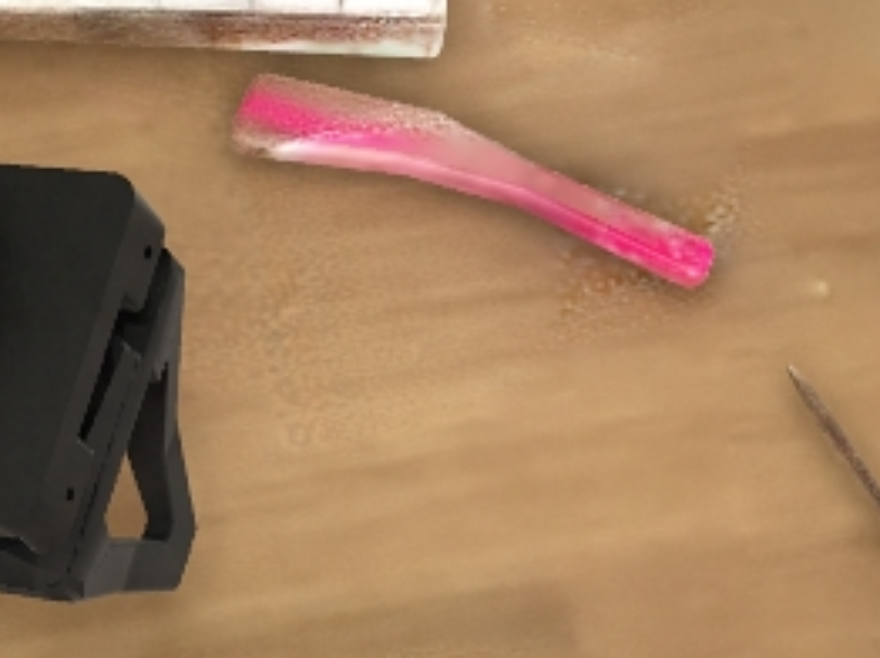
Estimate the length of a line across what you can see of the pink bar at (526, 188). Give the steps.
Real size ~ 12.9 cm
Edge pixels: (242, 103), (708, 243)
Apparent size = sqrt((708 - 242)**2 + (243 - 103)**2) = 487 px
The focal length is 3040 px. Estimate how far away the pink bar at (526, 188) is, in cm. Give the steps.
Depth = focal length * real size / apparent size = 3040 * 12.9 / 487 = 80.5 cm
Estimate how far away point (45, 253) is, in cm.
51.2
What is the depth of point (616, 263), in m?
0.804
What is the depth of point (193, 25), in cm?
81.6
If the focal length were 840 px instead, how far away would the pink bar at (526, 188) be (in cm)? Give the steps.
Depth = focal length * real size / apparent size = 840 * 12.9 / 487 = 22.3 cm
